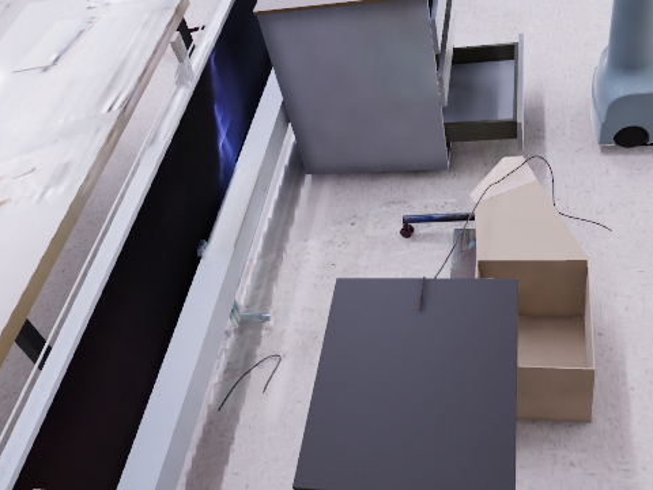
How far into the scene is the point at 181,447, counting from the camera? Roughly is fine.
7 ft
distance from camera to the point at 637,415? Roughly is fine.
8 ft
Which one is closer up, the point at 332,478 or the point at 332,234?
the point at 332,478
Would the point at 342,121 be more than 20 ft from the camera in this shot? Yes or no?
no
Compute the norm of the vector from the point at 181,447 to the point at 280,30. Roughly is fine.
5 ft
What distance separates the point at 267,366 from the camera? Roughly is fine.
9 ft
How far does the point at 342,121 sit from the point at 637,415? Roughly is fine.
5 ft
